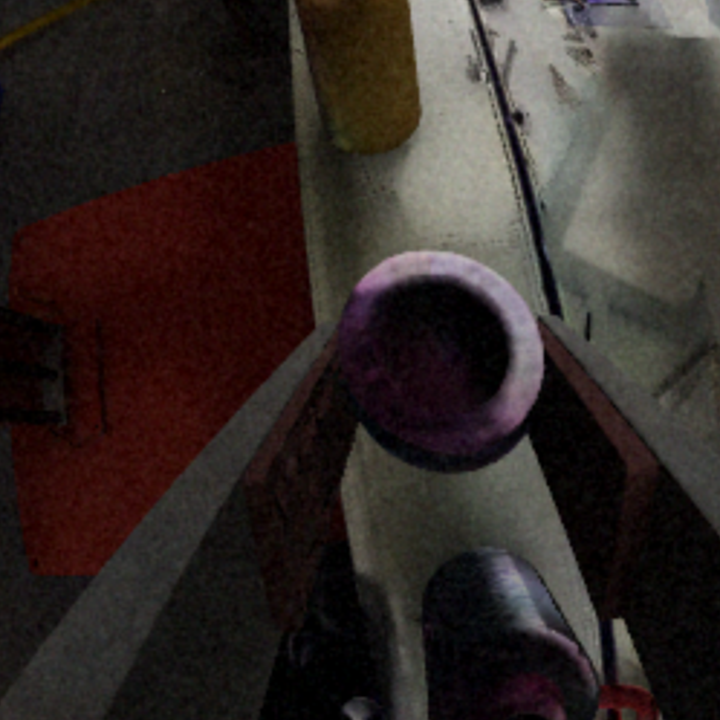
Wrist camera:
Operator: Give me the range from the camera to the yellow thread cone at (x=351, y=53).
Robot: Roughly 16.7 cm
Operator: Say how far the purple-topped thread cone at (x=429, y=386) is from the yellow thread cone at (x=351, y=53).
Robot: Roughly 15.1 cm
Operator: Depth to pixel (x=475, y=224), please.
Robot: Roughly 22.5 cm
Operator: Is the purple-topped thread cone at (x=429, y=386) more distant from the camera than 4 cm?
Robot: Yep
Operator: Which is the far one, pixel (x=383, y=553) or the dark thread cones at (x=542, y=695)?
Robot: Pixel (x=383, y=553)
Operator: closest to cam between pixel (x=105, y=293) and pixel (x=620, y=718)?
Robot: Pixel (x=620, y=718)
